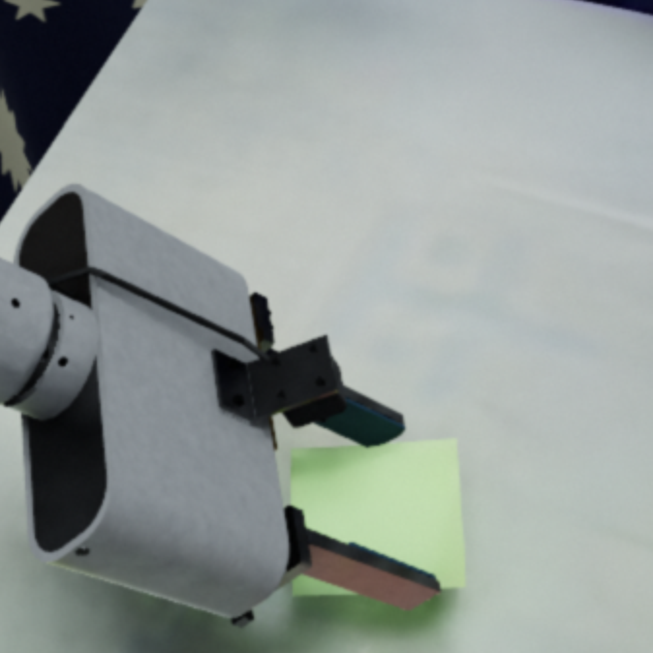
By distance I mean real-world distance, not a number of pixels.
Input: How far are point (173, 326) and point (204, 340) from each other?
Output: 1.6 centimeters
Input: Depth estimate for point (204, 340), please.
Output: 65.3 centimeters
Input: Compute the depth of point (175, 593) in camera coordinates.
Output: 60.4 centimeters
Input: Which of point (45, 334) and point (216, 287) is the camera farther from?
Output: point (216, 287)
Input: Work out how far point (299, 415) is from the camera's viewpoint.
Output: 64.8 centimeters
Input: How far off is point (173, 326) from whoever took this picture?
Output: 64.2 centimeters
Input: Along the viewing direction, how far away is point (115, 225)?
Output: 64.9 centimeters
